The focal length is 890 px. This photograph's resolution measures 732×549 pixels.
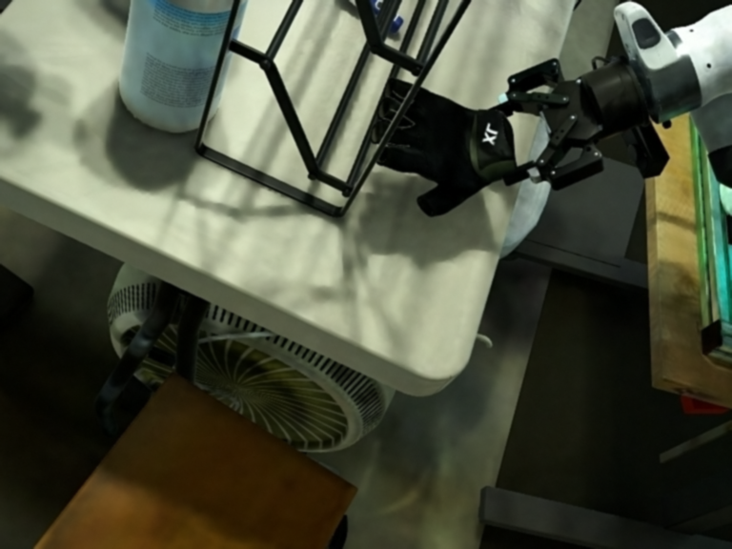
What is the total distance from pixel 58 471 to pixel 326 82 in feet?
3.046

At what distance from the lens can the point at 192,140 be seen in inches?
38.05

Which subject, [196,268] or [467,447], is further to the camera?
[467,447]

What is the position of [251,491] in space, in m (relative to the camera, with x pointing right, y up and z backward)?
(-0.146, -0.276, -1.135)

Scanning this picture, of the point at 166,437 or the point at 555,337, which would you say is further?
the point at 555,337

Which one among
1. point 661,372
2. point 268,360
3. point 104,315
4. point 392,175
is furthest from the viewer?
point 104,315

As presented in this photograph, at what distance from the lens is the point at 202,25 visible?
0.827 metres

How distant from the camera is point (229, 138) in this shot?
0.983 m

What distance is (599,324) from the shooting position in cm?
213.5

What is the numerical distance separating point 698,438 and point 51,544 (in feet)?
2.902

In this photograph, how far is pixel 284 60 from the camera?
41.78 inches

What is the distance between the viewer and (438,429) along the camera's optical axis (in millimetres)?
1877

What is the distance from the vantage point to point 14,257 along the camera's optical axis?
174.6cm

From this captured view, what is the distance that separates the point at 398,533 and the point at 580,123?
3.439ft

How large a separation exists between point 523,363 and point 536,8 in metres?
0.969

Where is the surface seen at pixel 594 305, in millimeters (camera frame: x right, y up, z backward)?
(552, -75, -2157)

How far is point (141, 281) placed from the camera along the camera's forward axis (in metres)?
1.307
